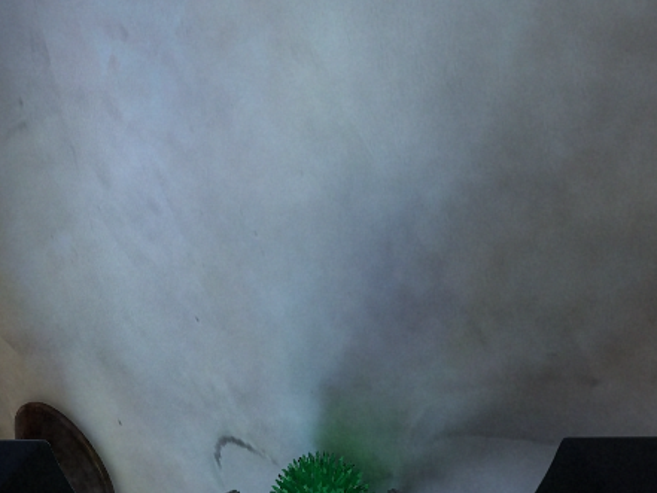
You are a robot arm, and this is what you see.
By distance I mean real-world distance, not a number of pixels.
Determine the distance from the spot at 251,200 to the spot at 380,121.
=> Approximately 0.052m
Need to know if the spot at 365,139 is further from the camera than the spot at 15,212.
=> No
What's the z-distance of the spot at 584,15 from the camera?
=> Approximately 0.085m
What distance is the spot at 380,121 from the camera at?
=> Approximately 0.110m
Along the viewing direction, how far away is the spot at 108,93?
=> Approximately 0.152m
What's the distance to the spot at 373,446 from the camera position?
=> Approximately 0.144m
What's the distance from my viewpoint to the spot at 251,200?
=> Approximately 0.137m
Estimate the true distance between the spot at 15,212 and the spot at 108,93.
=> Approximately 0.100m
